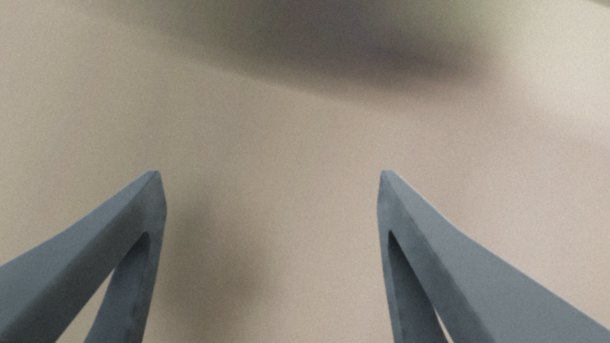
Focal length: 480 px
Prompt: how far left or right do the fingers have to go to be in line with point x=310, y=190
In cm, please.
Response: Maybe 2.3 cm to the right.

Prompt: What's the distance from the claw tips to point x=367, y=283? In cm, please.
Response: I'd put it at 43.4 cm.

Prompt: How far forward along the tool axis does point x=310, y=190 sit relative to the gripper's fingertips? In cm, please.
Response: 30.9 cm in the pointing direction.

Prompt: Please say whether point x=237, y=162 lies to the right of the robot's hand.
Response: nope

